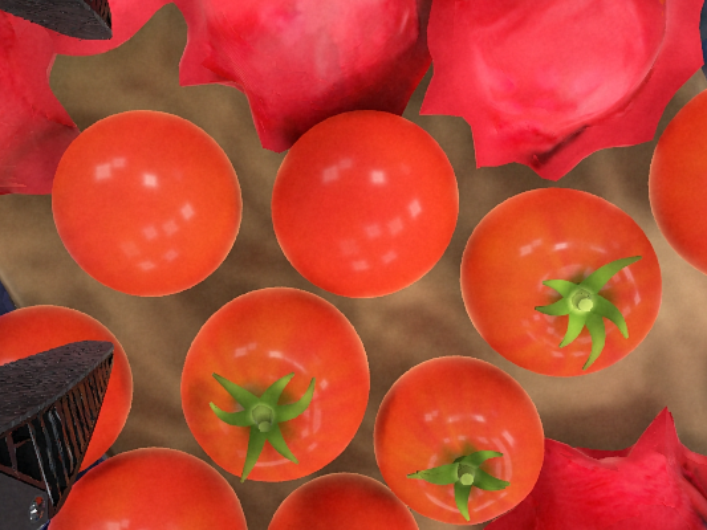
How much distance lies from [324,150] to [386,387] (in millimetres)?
107

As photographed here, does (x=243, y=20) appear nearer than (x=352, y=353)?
Yes

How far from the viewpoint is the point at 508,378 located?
0.23 m

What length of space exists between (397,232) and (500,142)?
2.21 inches

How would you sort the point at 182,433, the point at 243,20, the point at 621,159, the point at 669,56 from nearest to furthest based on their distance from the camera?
the point at 243,20 → the point at 669,56 → the point at 621,159 → the point at 182,433

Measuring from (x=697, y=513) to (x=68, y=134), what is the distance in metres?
0.25

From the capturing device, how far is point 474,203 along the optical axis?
0.25 meters

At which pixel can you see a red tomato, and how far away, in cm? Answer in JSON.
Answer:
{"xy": [154, 240], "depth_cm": 20.2}

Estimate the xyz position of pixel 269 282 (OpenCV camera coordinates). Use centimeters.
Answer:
(-3.2, 0.7, 26.2)

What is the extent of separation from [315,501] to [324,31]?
6.12 inches

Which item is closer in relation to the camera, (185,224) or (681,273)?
(185,224)

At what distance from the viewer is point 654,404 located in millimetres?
264

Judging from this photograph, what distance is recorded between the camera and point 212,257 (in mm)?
217

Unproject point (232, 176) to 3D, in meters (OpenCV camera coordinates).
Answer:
(-0.040, -0.029, 0.223)

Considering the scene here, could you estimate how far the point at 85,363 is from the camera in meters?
0.17

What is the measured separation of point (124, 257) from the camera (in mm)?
204

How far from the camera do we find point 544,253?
19.9cm

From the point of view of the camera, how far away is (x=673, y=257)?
0.26 metres
